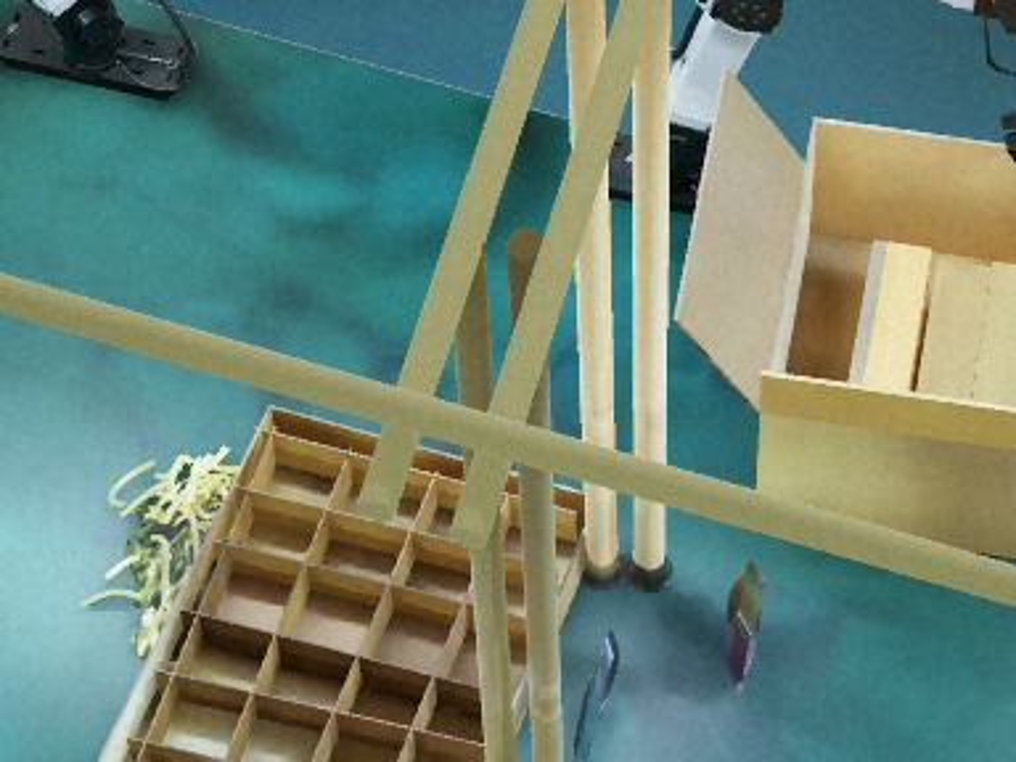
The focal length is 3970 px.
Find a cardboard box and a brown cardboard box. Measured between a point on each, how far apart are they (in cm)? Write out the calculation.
Cardboard box: at (874, 347), depth ~ 390.5 cm
Brown cardboard box: at (953, 377), depth ~ 389.4 cm
Gap in the image plane ~ 8.3 cm
Depth gap = 390.5 - 389.4 = 1.1 cm
Distance = sqrt(gap in the image plane**2 + depth gap**2) = sqrt(8.3**2 + 1.1**2) = 8.4 cm
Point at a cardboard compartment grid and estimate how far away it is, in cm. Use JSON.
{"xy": [305, 718], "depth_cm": 378.9}
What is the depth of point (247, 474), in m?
3.911
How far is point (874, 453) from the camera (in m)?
3.786
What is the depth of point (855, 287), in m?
4.073
